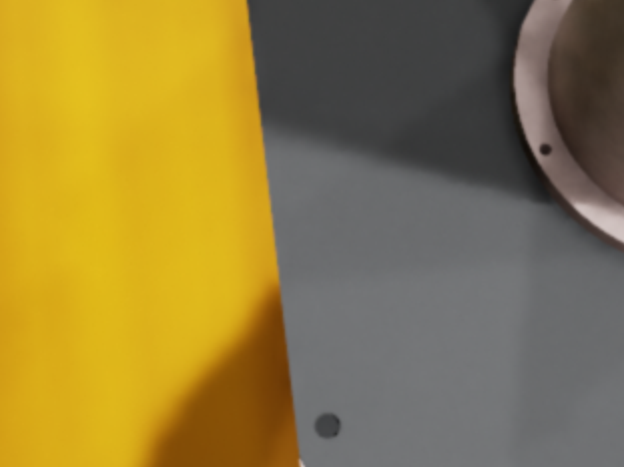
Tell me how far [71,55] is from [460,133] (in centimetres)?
71.7

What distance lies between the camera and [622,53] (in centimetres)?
75.6

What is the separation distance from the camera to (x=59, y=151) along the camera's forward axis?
0.530 ft

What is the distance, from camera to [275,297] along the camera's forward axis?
15.9 cm

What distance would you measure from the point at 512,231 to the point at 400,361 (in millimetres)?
90

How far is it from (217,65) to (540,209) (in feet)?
2.33

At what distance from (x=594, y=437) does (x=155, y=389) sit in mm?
697

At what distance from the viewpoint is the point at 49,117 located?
0.533 feet

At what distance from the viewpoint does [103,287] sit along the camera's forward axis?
0.518 feet

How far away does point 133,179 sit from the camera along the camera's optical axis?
6.35 inches

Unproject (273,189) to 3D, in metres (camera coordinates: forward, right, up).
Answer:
(0.855, -0.019, 0.022)

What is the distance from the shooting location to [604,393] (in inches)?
32.98

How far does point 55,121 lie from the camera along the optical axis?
162 mm

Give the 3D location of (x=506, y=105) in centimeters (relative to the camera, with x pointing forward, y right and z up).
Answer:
(88.1, 10.1, 6.7)

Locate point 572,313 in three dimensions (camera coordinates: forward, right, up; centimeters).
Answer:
(84.9, 12.9, -4.0)

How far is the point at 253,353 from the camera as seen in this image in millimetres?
157
